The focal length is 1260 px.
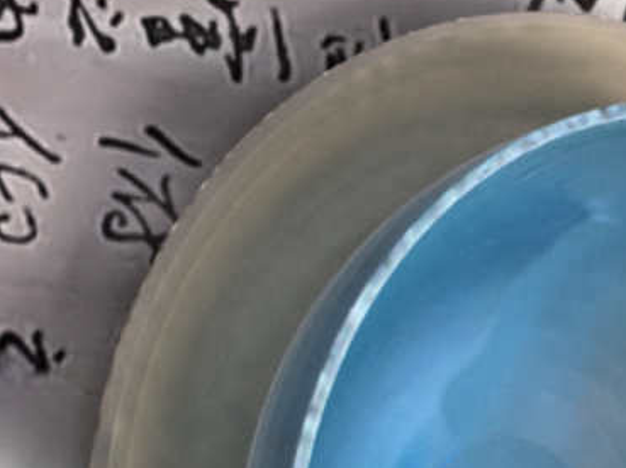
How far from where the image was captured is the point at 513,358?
0.26 meters

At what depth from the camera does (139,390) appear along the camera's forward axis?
8.90 inches

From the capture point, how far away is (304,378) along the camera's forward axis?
0.602 ft

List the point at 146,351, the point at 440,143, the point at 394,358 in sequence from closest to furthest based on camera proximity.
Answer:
the point at 146,351 < the point at 394,358 < the point at 440,143

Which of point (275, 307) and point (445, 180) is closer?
point (445, 180)

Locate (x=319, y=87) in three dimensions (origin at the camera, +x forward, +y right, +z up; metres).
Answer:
(0.238, 0.001, 0.028)

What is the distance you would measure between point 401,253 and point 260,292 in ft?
0.23

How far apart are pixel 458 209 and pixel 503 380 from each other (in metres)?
0.05

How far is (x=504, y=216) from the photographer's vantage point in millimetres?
241

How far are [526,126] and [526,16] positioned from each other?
0.095ft

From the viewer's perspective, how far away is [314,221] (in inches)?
10.13

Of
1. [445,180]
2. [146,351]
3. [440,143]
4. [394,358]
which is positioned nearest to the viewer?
[445,180]

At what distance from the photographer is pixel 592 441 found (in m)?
0.27

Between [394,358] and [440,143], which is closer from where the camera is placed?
[394,358]

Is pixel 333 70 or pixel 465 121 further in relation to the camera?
pixel 465 121

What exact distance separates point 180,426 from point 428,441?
5.1 centimetres

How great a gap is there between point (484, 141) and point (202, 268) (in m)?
0.07

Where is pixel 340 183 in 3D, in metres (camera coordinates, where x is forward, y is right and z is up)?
(0.260, 0.006, 0.010)

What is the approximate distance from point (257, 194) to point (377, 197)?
3.2cm

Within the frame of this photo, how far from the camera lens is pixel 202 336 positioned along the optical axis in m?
0.24

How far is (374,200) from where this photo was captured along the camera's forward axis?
0.26m

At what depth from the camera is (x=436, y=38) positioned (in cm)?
24.9

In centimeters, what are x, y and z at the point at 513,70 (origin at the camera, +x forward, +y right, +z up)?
(26.7, 4.2, 3.4)
